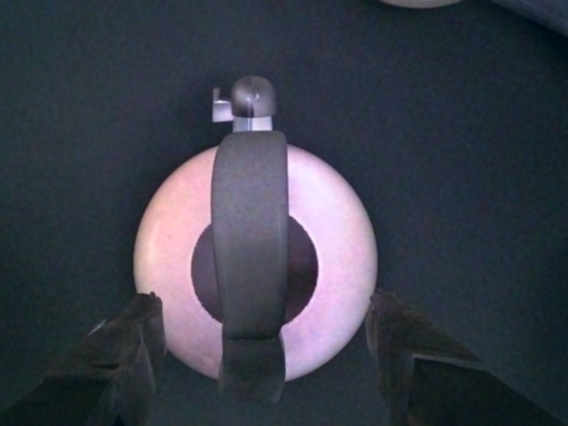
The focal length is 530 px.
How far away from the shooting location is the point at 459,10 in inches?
11.60

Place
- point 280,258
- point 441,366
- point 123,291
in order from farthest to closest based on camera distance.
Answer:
point 123,291 → point 280,258 → point 441,366

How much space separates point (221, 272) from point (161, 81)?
0.160 meters

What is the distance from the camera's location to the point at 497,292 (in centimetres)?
29.3

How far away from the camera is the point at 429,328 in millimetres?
105

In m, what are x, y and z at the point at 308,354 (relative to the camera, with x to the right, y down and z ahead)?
(0.010, 0.061, 0.232)

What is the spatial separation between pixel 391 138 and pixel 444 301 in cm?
9.3

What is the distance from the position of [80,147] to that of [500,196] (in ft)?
0.752

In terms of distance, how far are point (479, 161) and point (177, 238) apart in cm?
17.1

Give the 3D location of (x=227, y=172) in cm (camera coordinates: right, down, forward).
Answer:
(-1.8, -1.3, 16.5)

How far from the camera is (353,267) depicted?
0.232 metres

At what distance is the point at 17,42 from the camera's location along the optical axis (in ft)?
0.933

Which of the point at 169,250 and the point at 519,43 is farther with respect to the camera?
the point at 519,43

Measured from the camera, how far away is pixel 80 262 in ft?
0.931

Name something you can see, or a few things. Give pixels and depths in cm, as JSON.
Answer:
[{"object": "toy kettle", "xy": [296, 242], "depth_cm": 28.7}]

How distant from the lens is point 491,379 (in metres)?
0.091

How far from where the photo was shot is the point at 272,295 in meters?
0.164
